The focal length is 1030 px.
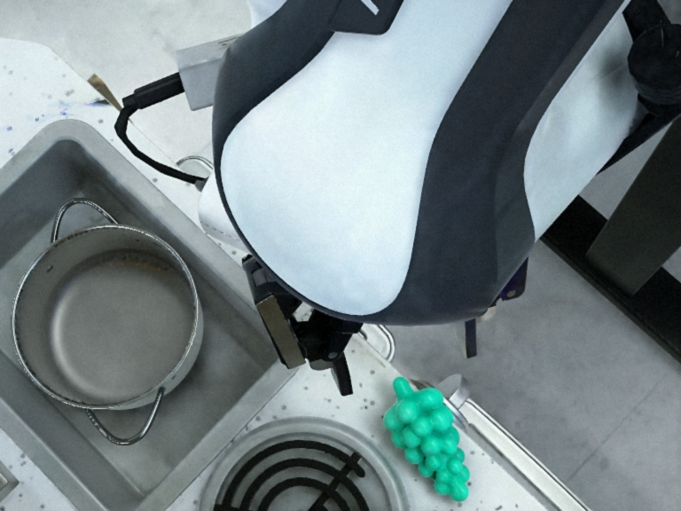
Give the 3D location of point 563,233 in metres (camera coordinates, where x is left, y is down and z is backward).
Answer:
(-0.267, -0.026, -1.238)

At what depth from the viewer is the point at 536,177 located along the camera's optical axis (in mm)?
257

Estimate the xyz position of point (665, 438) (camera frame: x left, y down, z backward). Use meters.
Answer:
(-0.379, 0.214, -1.206)

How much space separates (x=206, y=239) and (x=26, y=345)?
5.79 inches

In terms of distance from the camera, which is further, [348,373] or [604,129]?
[348,373]

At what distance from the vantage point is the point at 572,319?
1248 millimetres

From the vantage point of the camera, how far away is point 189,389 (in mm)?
753

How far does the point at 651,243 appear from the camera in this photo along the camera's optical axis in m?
1.026

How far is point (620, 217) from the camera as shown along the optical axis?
1.035 metres

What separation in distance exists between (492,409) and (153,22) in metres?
0.674

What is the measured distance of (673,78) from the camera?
0.836ft

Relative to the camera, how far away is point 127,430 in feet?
2.452

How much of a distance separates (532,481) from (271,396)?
230mm

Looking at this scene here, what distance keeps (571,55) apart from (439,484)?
1.558 feet

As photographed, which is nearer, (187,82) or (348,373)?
(187,82)

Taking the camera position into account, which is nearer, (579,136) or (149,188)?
(579,136)

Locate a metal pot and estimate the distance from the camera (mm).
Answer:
(81,302), 772 mm

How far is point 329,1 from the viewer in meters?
0.223
